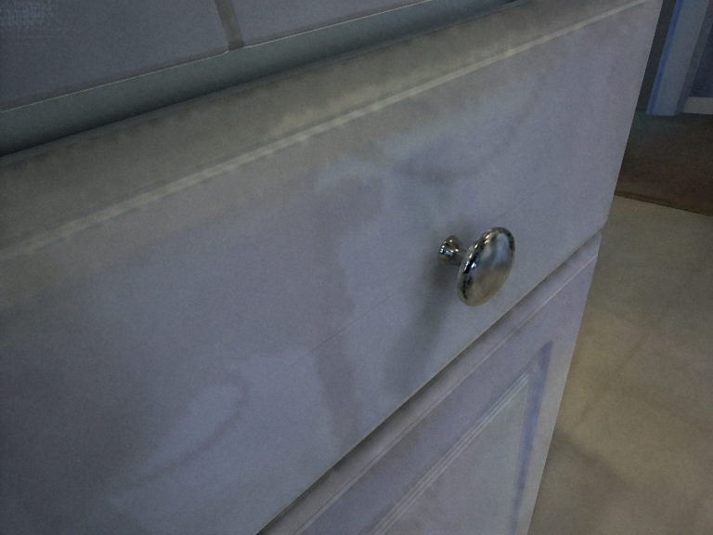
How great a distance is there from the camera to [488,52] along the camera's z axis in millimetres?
121

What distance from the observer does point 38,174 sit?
2.60 inches

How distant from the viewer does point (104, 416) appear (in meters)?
0.086

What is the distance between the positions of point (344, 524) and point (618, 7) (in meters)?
0.268

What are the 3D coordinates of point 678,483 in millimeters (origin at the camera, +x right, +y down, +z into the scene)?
(630, 423, 726)

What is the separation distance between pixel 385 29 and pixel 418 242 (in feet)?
0.225

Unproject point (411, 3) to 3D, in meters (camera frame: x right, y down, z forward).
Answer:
(0.013, -0.061, 0.085)

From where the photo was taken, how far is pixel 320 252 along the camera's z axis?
0.107 meters

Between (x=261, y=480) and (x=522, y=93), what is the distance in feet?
0.556

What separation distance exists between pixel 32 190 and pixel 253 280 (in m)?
0.047

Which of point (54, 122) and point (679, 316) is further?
point (679, 316)

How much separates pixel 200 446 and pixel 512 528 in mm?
557

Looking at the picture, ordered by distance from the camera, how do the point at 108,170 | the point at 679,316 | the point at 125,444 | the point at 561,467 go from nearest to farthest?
the point at 108,170 < the point at 125,444 < the point at 561,467 < the point at 679,316

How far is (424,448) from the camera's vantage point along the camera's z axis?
209 mm

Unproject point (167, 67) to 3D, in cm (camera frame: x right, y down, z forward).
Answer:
(-3.1, -3.3, 6.2)

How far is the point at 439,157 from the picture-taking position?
12.4 centimetres

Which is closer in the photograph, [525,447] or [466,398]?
[466,398]

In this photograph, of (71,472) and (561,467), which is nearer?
(71,472)

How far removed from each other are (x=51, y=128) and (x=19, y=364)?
0.047 meters

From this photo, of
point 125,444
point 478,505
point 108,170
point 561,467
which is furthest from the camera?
point 561,467

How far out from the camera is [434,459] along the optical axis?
0.773ft

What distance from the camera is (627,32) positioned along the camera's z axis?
0.170m

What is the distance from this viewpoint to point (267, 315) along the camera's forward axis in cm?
10.4
